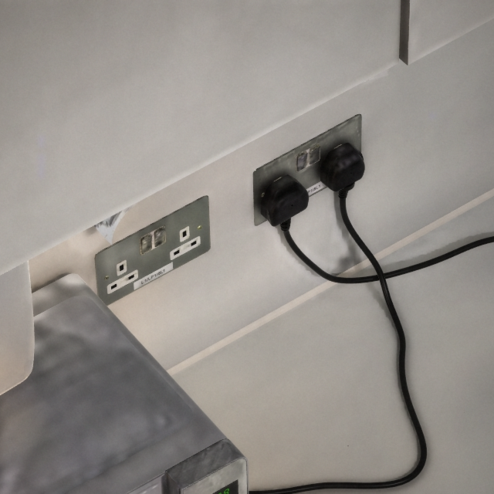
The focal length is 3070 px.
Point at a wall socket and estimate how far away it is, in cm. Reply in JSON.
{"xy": [186, 223], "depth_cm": 324.6}
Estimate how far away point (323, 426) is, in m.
3.341
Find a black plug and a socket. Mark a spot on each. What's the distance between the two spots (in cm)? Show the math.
Black plug: at (349, 171), depth ≈ 332.8 cm
Socket: at (334, 139), depth ≈ 331.4 cm
Difference across the image ≈ 3.8 cm
Depth difference = 332.8 − 331.4 = 1.4 cm
Distance = √(difference across the image² + depth difference²) = √(3.8² + 1.4²) = 4.0 cm
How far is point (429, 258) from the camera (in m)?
3.503
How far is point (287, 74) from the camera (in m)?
2.714
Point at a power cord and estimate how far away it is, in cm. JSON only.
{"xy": [402, 375], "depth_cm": 337.7}
